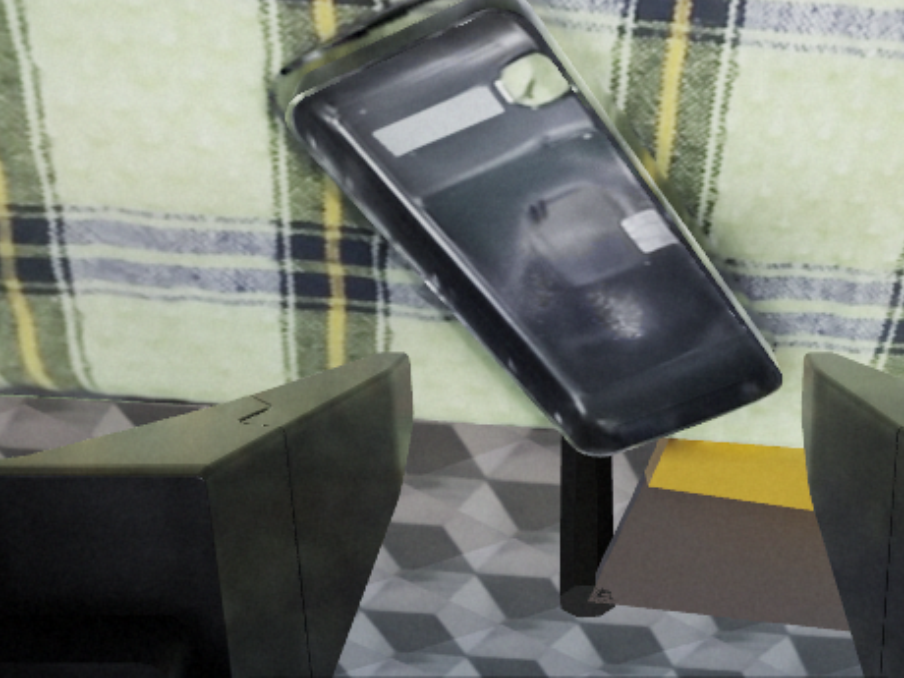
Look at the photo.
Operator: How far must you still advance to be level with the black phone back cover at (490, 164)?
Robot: 12.8 centimeters
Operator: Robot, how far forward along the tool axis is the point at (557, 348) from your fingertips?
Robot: 14.6 centimeters
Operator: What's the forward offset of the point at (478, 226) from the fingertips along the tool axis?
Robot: 13.3 centimeters
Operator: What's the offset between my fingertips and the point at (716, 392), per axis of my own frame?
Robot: right by 2.1 centimeters, down by 8.7 centimeters, forward by 14.9 centimeters
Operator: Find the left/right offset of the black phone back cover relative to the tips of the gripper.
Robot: left by 2.8 centimeters
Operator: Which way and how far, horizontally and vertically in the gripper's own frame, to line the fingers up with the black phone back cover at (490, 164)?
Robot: left by 2.8 centimeters, down by 2.1 centimeters
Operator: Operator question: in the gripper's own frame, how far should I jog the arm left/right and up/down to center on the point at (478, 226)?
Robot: left by 3.2 centimeters, down by 3.8 centimeters
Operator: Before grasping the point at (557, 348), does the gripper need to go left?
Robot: yes
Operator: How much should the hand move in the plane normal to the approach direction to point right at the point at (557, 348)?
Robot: left by 1.6 centimeters, down by 7.4 centimeters
